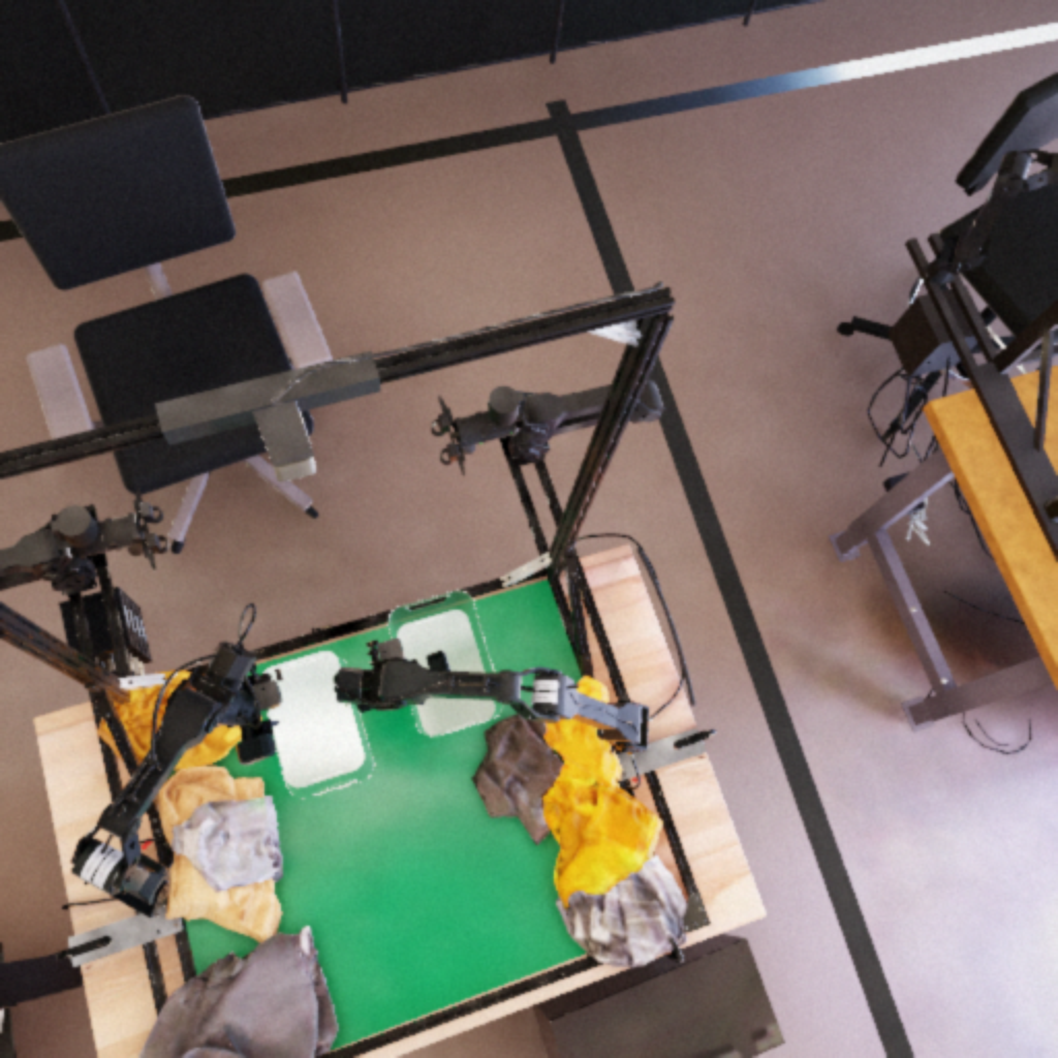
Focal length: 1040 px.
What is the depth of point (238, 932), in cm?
188.0
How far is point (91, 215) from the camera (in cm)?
234.5
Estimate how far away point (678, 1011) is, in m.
2.238
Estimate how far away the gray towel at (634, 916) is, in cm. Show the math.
Physical size ≈ 21.0 cm
Edge pixels: (577, 942), (681, 896)
Size in pixels = sqrt((681 - 577)^2 + (942 - 896)^2) = 114 px
Depth = focal length * physical size / size in pixels = 1040 * 21.0 / 114 = 191.6 cm
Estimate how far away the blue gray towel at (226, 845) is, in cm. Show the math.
Physical size ≈ 18.1 cm
Edge pixels: (176, 851), (278, 839)
Size in pixels = sqrt((278 - 176)^2 + (851 - 839)^2) = 103 px
Depth = focal length * physical size / size in pixels = 1040 * 18.1 / 103 = 182.8 cm
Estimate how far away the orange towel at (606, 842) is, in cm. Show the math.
Physical size ≈ 19.5 cm
Edge pixels: (596, 779), (614, 886)
Size in pixels = sqrt((614 - 596)^2 + (886 - 779)^2) = 109 px
Depth = focal length * physical size / size in pixels = 1040 * 19.5 / 109 = 186.1 cm
